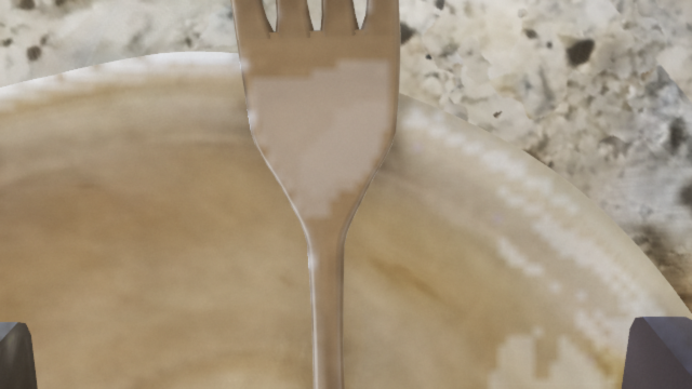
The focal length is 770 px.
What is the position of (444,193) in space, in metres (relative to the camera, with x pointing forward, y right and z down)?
(0.129, 0.017, 0.000)

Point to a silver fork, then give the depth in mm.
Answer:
(322, 110), 119 mm

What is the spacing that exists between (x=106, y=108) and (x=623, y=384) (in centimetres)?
8.6

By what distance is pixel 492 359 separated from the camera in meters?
0.16

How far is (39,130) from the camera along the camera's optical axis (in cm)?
12.5

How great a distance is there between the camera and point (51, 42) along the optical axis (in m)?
0.21

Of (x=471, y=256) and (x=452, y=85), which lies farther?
(x=452, y=85)

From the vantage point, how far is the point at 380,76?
0.385 feet

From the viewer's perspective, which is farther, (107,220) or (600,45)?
(600,45)

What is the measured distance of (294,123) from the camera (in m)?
0.12

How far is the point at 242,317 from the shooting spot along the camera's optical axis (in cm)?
17.9

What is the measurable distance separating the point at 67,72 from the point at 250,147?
3.2cm

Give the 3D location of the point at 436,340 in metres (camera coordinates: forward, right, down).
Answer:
(0.167, 0.020, 0.032)

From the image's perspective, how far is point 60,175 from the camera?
0.451 feet

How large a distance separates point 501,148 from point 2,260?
0.324 ft

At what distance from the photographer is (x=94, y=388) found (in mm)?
176

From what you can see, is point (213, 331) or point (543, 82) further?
point (543, 82)

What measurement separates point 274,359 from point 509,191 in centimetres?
8.3
